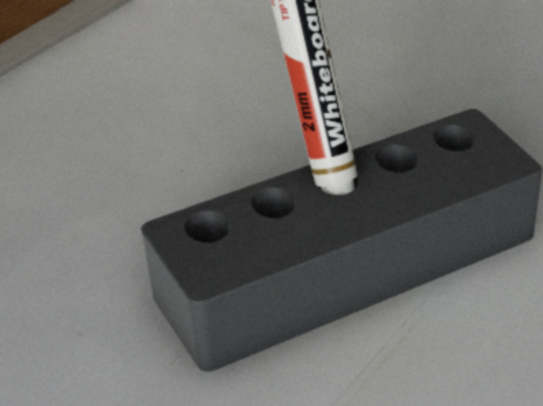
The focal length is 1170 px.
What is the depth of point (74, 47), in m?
0.556
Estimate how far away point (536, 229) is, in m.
0.470
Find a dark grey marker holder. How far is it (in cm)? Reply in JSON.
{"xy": [238, 247], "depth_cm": 40.7}
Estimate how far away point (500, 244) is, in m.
0.455
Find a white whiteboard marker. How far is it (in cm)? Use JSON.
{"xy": [314, 111], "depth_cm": 41.8}
